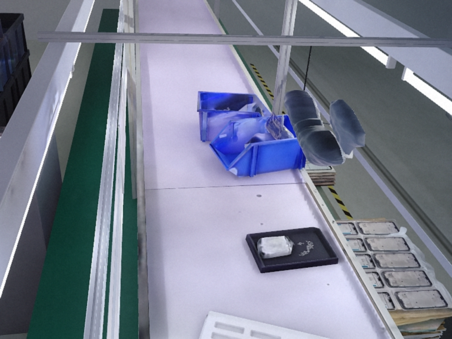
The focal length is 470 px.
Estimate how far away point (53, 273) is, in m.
1.92
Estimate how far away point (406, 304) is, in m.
1.60
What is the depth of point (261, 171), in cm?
180.3
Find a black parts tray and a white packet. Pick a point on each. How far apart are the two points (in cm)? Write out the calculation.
Black parts tray: pixel (295, 261), depth ≈ 138.8 cm
White packet: pixel (273, 247), depth ≈ 141.2 cm
Offset across the image ≈ 7.1 cm
Depth offset = 141.2 - 138.8 = 2.4 cm
Straight-line distance = sqrt(offset across the image^2 + depth offset^2) = sqrt(7.1^2 + 2.4^2) = 7.5 cm
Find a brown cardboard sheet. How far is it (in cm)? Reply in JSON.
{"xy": [403, 321], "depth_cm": 154.8}
